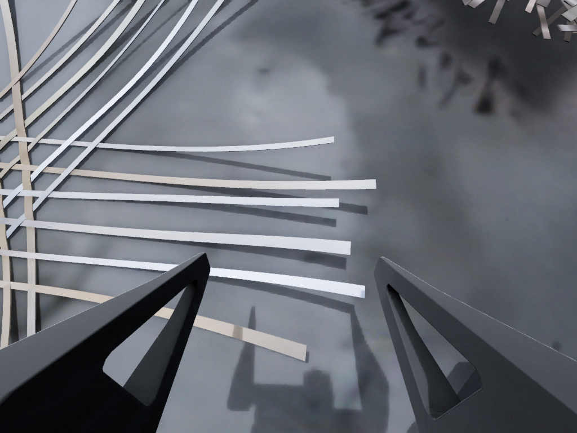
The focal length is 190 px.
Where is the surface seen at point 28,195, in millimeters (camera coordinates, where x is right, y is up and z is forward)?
(-324, 26, 232)

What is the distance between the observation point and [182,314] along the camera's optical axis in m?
0.091

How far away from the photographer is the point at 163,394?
0.254 ft

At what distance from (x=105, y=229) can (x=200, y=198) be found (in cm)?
12.0

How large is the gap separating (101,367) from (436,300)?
0.349 feet

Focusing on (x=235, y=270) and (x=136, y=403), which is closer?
(x=136, y=403)

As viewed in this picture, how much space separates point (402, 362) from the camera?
8.4cm

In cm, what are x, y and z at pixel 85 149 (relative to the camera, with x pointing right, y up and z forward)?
(-26.6, 8.7, 24.4)

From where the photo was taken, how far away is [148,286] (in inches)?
2.84

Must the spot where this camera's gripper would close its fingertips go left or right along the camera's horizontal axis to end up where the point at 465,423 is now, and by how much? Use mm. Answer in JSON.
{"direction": "right", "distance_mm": 50}

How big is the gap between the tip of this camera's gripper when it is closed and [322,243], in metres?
0.082

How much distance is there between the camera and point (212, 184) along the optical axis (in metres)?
0.223

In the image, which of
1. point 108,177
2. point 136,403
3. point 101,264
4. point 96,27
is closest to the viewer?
point 136,403

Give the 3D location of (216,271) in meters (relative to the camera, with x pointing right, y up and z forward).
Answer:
(-0.074, -0.056, 0.191)

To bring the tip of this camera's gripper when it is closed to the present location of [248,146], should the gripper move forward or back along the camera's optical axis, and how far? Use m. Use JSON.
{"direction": "forward", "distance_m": 0.105}

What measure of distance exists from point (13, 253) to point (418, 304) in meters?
0.399

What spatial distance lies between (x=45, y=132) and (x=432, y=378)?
0.460 meters

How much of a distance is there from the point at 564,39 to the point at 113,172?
1.971 ft

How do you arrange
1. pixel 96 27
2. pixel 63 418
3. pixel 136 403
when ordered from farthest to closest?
pixel 96 27 > pixel 136 403 > pixel 63 418

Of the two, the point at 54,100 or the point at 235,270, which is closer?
the point at 235,270

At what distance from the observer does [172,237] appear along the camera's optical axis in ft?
0.695

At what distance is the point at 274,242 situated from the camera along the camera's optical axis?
195mm

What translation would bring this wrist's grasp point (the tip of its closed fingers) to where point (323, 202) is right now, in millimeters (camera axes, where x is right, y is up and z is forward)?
(34, 42, 83)

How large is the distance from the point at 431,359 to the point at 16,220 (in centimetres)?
42.4

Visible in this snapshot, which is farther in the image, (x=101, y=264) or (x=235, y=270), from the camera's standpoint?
(x=101, y=264)

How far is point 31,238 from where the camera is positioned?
222 millimetres

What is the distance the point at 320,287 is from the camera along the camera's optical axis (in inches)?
6.39
